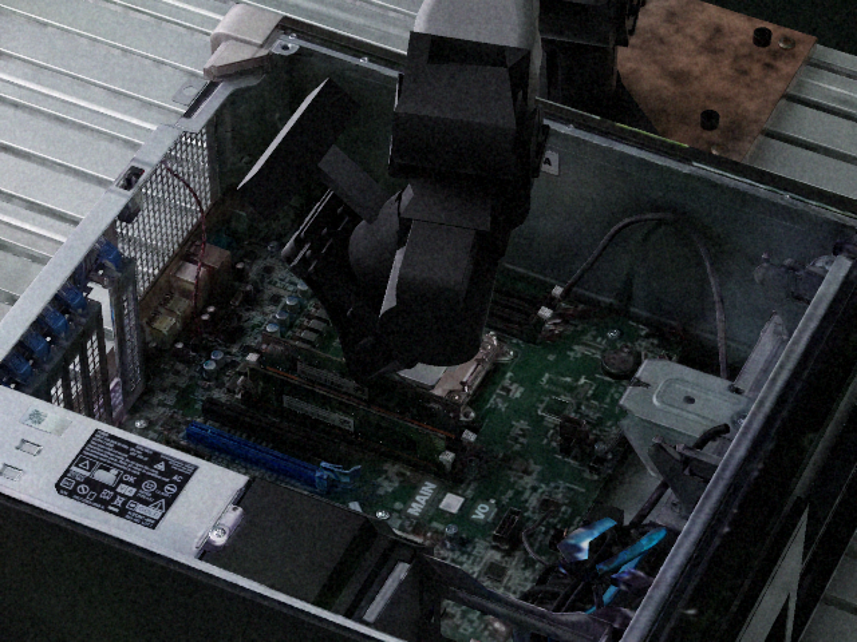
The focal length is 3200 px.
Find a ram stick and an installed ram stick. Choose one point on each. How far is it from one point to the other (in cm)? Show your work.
Ram stick: at (288, 357), depth ≈ 194.4 cm
Installed ram stick: at (335, 408), depth ≈ 192.4 cm
Difference across the image ≈ 4.2 cm
Depth difference = 194.4 - 192.4 = 2.0 cm
Straight-line distance = √(difference across the image² + depth difference²) = √(4.2² + 2.0²) = 4.7 cm
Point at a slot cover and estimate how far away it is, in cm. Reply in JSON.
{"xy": [91, 318], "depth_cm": 186.4}
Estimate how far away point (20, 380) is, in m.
1.81
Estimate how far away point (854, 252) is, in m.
1.84
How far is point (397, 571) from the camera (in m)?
1.69
